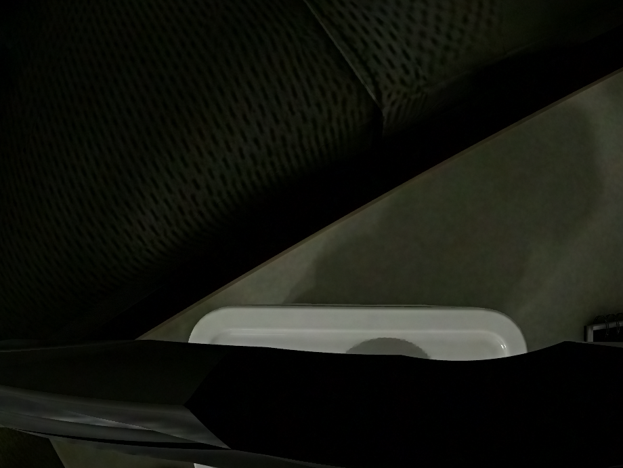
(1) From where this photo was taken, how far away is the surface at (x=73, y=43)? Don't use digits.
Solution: four hundred thirty-one millimetres
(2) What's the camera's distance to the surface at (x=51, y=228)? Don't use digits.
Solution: three hundred ninety-one millimetres
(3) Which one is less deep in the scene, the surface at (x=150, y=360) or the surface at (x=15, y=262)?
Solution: the surface at (x=150, y=360)
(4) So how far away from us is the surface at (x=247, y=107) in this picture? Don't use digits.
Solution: four hundred nineteen millimetres
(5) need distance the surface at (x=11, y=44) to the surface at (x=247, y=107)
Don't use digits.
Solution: three hundred ninety-seven millimetres
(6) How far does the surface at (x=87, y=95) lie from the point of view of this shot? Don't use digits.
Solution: four hundred sixteen millimetres
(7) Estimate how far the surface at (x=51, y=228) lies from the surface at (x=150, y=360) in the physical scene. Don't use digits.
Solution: four hundred seventy millimetres
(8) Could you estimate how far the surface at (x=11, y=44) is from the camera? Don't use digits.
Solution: four hundred thirty-four millimetres
